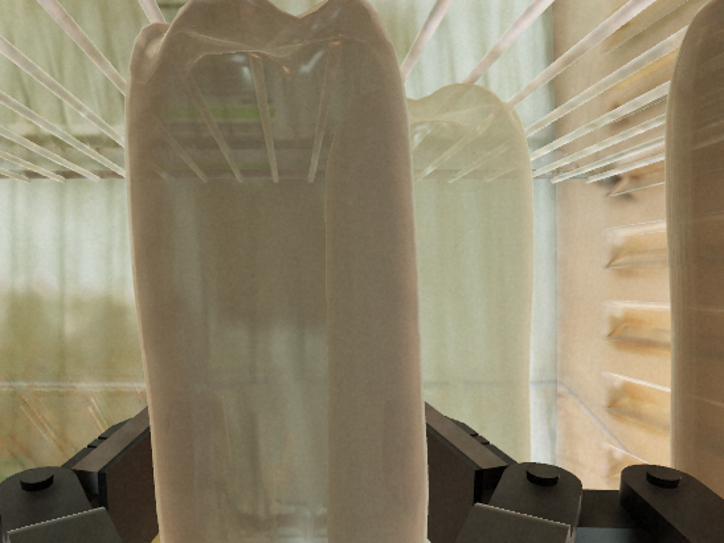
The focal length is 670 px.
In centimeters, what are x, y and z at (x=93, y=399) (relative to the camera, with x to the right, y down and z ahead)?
(-18.5, 8.8, 44.5)

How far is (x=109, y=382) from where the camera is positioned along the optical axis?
1.464 ft

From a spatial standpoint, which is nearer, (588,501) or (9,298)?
(588,501)

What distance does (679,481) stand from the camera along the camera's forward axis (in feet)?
0.36

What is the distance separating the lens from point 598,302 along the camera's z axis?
0.43 m

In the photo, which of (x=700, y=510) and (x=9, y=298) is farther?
(x=9, y=298)

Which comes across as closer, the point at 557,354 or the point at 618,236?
the point at 618,236

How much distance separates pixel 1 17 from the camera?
43.9 centimetres

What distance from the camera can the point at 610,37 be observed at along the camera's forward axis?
42.0 cm

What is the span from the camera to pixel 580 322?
452 mm

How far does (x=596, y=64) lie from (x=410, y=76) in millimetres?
117

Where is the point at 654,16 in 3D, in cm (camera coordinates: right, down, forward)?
(16.0, -14.1, 38.6)

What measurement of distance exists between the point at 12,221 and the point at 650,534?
446 mm

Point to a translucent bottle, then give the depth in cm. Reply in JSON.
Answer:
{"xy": [295, 171], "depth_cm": 9.8}

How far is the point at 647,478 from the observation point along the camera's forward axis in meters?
0.11

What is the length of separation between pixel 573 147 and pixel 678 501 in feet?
1.26

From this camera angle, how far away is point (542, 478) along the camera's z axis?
0.11 meters
